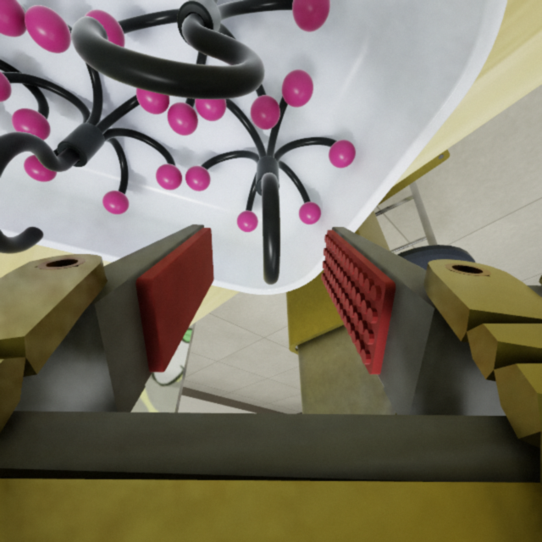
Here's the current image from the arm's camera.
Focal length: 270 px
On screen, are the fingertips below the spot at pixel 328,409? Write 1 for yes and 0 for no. 0.
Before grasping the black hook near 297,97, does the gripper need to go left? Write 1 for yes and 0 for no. 0
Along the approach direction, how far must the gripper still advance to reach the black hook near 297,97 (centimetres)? 8.4 centimeters.
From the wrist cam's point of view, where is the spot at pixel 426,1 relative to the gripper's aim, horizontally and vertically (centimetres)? The offset is 8.4 centimeters right and 11.7 centimeters up.
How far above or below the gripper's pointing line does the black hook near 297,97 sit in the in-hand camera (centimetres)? You need 7.4 centimeters up.
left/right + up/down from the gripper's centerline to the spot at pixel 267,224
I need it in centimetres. About 0.0 centimeters left and 0.9 centimeters up.
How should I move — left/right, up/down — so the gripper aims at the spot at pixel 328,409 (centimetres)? 6.3 centimeters right and 20.7 centimeters down should do it.
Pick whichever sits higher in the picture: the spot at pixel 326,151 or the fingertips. In the picture, the spot at pixel 326,151 appears higher than the fingertips.
